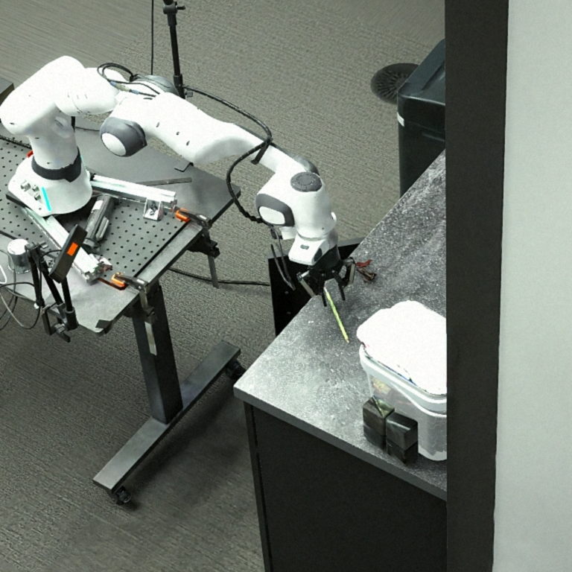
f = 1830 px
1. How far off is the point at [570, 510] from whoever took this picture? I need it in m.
3.55 metres
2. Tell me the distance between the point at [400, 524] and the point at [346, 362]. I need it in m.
0.39 metres
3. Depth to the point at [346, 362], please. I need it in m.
4.20 metres
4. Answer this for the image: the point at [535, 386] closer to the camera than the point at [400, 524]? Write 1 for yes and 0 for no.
1
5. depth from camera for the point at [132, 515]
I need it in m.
5.01 metres
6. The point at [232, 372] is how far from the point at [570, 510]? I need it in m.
1.88 metres
